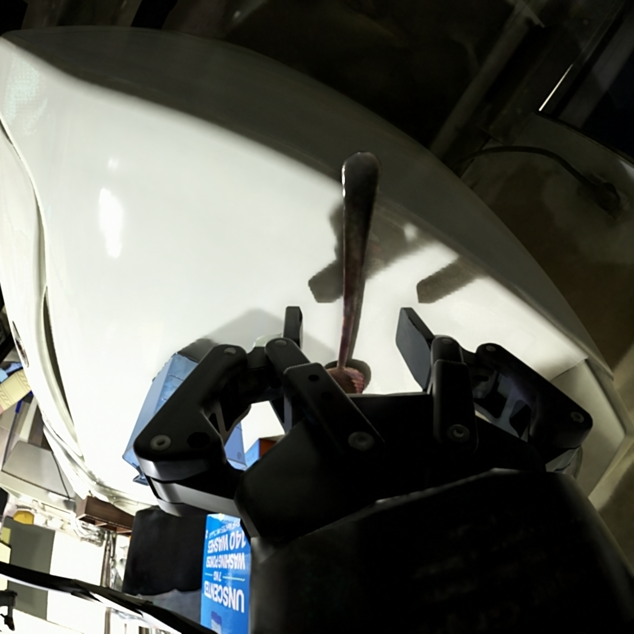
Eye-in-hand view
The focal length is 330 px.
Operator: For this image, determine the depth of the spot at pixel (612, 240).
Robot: 0.467 meters
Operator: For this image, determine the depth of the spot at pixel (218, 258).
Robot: 0.154 meters
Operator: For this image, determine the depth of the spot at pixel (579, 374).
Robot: 0.244 meters
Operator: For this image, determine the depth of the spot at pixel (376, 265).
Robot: 0.161 meters
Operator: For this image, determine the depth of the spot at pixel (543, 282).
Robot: 0.323 meters
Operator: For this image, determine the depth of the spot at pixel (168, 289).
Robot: 0.165 meters
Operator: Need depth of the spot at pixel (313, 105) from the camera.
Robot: 0.262 meters
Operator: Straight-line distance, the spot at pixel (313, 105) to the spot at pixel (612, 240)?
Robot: 0.649 meters
